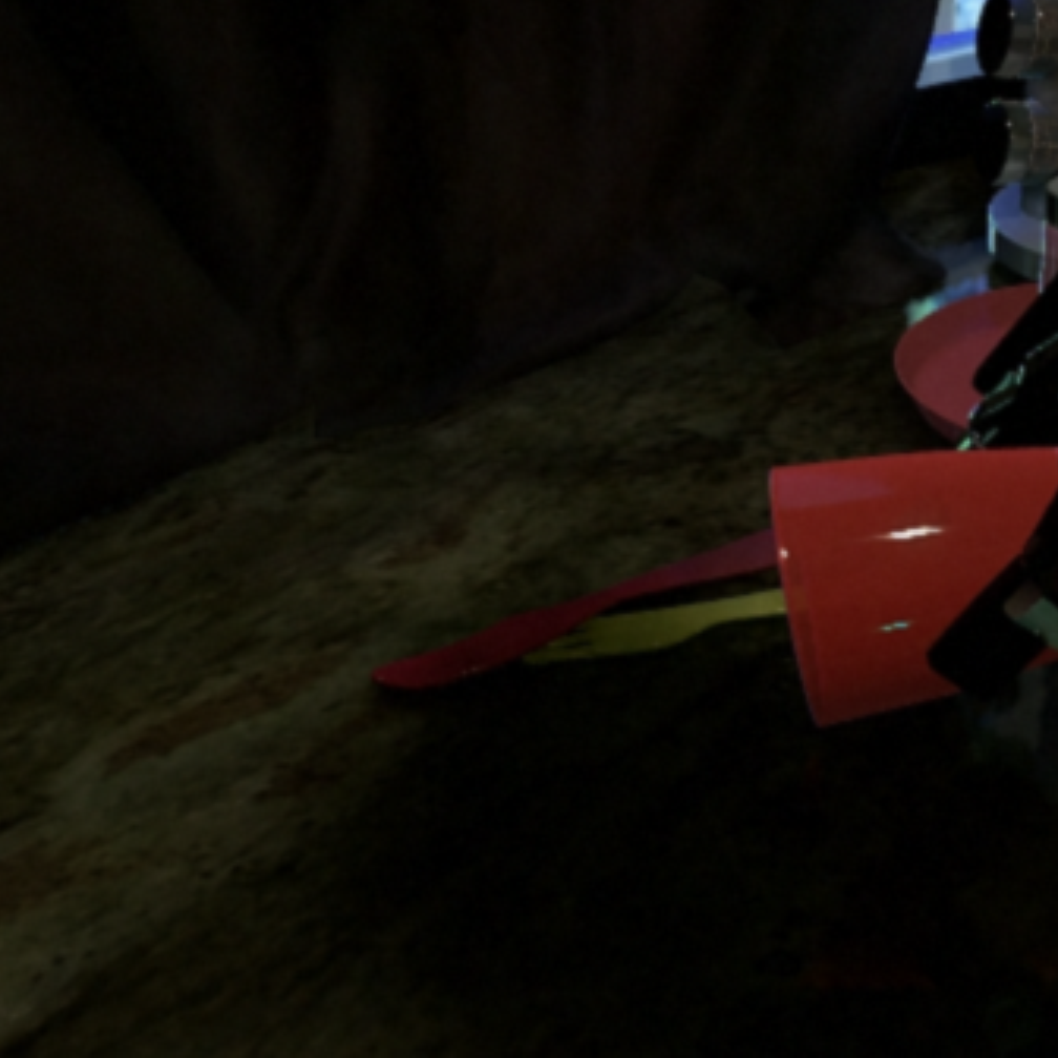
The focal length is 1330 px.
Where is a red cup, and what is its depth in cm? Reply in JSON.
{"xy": [971, 514], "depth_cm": 34.6}
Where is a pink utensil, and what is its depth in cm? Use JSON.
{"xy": [461, 656], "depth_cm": 44.2}
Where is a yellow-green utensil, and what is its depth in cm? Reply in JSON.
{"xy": [631, 631], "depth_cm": 45.5}
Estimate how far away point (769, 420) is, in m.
0.598
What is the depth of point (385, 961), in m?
0.344
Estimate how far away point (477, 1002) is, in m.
0.331
